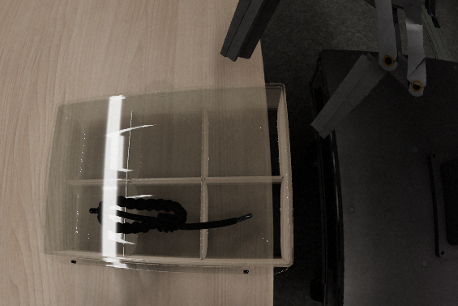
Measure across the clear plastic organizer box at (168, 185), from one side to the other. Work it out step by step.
True span: about 12.9 cm
Opposite edges: (166, 271), (172, 84)
Span in the image = sqrt((172 - 166)^2 + (271 - 84)^2) = 187 px
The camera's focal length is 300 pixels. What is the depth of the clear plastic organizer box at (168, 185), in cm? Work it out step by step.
Distance = focal length * true span / span in the image = 300 * 12.9 / 187 = 20.7 cm
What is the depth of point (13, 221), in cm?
26.6
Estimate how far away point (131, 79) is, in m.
0.27
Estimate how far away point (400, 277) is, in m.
0.38
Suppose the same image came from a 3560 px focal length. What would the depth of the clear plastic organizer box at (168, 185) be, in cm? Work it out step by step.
Distance = focal length * true span / span in the image = 3560 * 12.9 / 187 = 245.6 cm
